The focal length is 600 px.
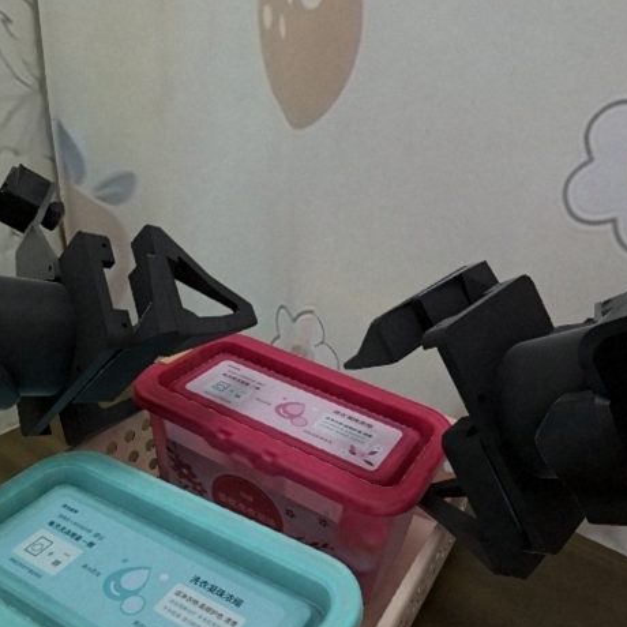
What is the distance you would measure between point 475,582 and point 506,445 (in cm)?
18.8

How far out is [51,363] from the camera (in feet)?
0.913

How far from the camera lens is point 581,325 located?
265 mm

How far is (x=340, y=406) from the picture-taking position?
36.0 cm

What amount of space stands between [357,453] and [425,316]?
4.16 inches

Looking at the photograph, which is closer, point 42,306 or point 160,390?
point 42,306

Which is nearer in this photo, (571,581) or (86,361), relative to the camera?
(86,361)

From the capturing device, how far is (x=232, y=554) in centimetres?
26.0

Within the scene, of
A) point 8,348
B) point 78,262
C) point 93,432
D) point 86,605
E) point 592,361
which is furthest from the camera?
point 93,432

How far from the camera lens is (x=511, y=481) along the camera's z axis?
0.223 meters

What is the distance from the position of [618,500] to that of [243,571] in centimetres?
15.2

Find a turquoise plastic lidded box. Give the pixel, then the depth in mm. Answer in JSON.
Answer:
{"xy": [115, 570], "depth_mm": 248}

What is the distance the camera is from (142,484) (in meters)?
0.290

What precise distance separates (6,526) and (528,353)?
0.241 metres

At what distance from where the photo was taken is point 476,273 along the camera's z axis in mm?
266

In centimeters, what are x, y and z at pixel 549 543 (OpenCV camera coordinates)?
(9.3, 9.1, 22.5)

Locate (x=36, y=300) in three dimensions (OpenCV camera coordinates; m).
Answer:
(-0.126, -0.005, 0.278)

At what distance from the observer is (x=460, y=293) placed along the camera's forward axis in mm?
264
